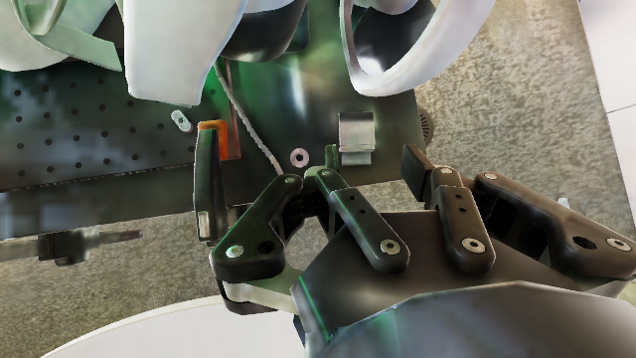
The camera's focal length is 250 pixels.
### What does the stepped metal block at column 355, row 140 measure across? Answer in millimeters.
31mm

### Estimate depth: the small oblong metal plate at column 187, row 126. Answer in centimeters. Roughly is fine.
22cm

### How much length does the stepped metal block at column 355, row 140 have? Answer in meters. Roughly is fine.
0.05m

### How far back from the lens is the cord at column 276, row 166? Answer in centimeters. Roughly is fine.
21cm

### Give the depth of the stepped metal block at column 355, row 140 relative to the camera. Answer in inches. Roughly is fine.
9in

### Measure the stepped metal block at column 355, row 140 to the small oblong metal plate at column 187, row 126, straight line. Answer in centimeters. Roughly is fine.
15cm

